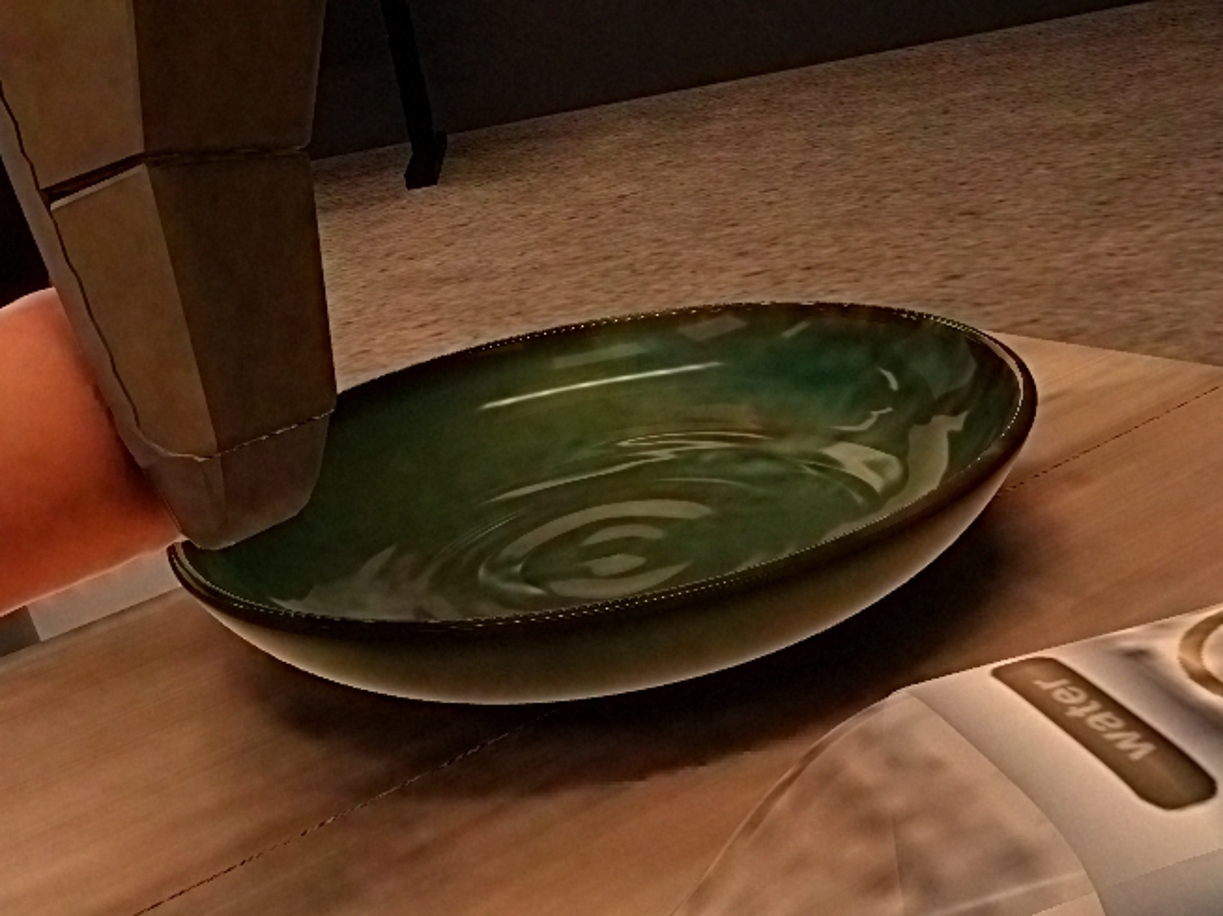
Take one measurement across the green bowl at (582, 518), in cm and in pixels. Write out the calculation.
Physical size ≈ 17.5 cm
Edges: (187, 590), (1033, 421)
Size in the image = sqrt((1033 - 187)^2 + (590 - 421)^2) = 863 px
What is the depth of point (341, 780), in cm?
33.4
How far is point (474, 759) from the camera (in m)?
0.332
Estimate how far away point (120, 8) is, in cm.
19.0
